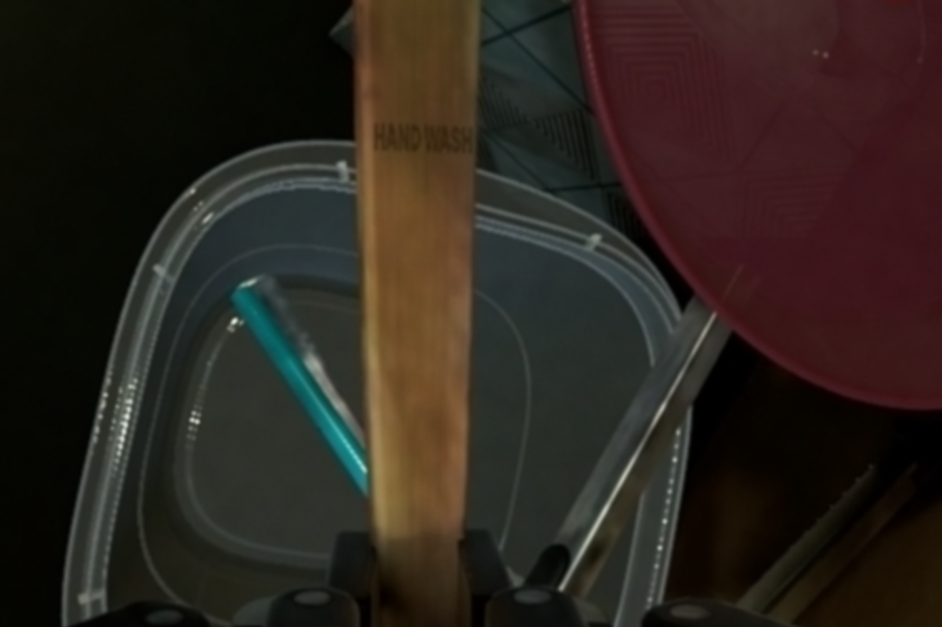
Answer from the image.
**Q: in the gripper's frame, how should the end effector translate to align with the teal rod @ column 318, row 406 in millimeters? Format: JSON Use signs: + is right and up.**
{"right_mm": -24, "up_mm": 12}

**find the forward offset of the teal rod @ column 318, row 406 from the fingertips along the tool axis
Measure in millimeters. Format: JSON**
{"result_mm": 131}

